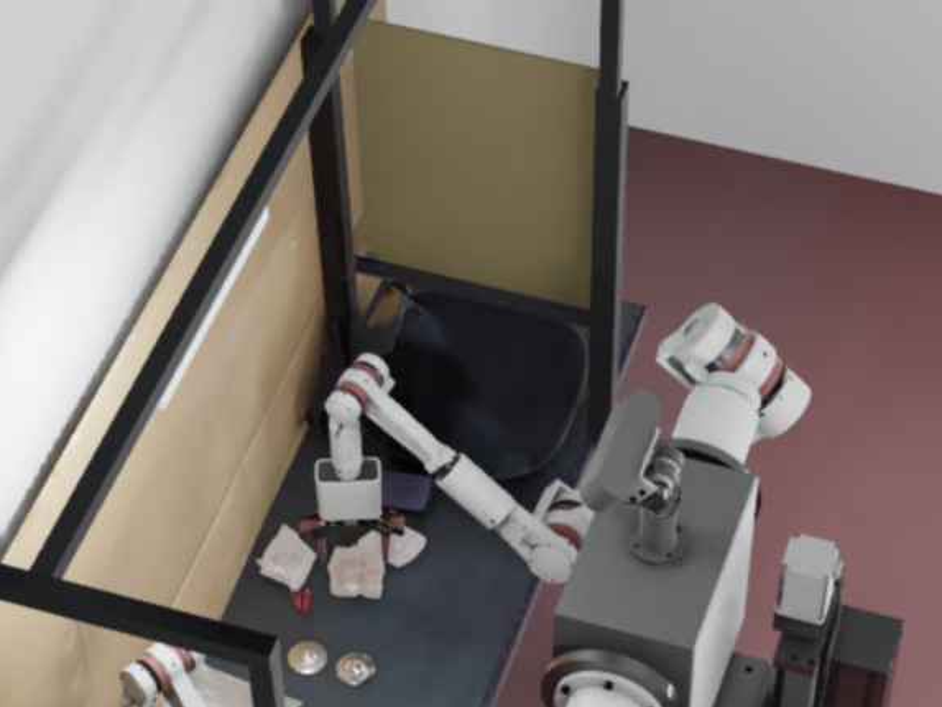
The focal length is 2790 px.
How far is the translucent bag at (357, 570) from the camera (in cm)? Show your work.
Actual size ≈ 7.9 cm
Endpoints: (329, 569), (384, 572)
Size in the image = √((384 - 329)² + (572 - 569)²) = 55 px
Depth = focal length · actual size / size in the image = 2790 · 7.9 / 55 = 400.7 cm
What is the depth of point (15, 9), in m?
2.883
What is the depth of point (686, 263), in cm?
533.8
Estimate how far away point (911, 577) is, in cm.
485.6
